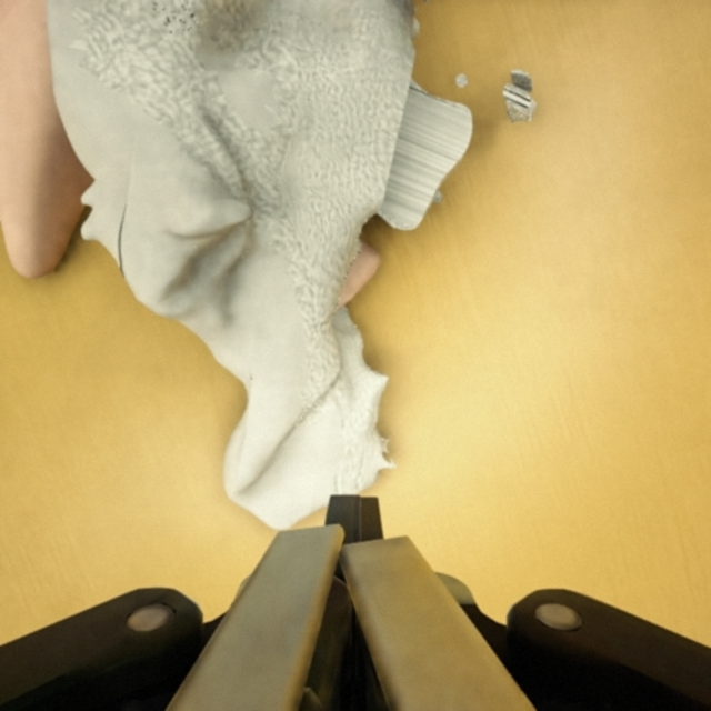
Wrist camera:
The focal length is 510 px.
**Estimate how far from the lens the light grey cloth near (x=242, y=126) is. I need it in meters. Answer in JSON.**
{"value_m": 0.194}

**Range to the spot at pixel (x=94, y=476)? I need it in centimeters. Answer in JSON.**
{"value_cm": 31.1}

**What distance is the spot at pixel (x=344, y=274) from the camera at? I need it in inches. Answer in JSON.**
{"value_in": 9.6}

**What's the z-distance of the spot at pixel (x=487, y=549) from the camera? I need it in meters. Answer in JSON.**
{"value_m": 0.313}

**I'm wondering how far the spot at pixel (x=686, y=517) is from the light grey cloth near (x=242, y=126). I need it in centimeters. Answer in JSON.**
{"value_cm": 33.0}

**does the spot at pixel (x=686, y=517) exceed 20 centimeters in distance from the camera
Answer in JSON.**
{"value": true}

